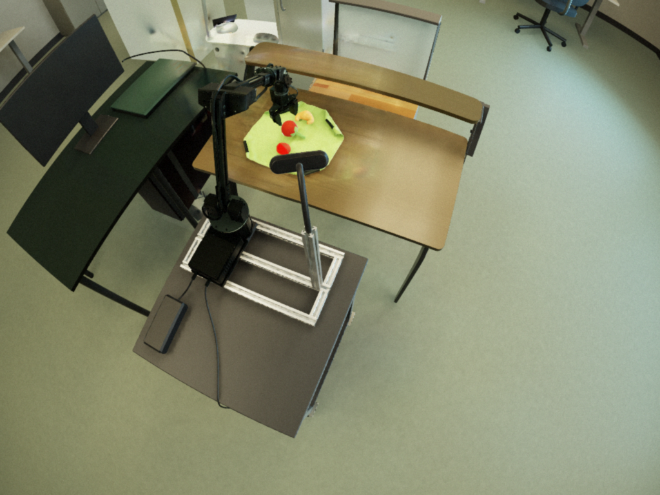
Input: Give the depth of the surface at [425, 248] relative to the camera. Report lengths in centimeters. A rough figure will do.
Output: 108
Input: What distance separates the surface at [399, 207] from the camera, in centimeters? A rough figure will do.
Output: 93
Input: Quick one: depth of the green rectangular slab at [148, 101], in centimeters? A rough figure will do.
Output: 123
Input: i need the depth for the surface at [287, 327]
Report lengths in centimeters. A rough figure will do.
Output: 78
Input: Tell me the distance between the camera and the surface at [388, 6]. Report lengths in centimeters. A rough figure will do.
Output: 99
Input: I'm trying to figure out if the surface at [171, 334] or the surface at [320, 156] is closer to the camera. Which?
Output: surface at [320, 156]
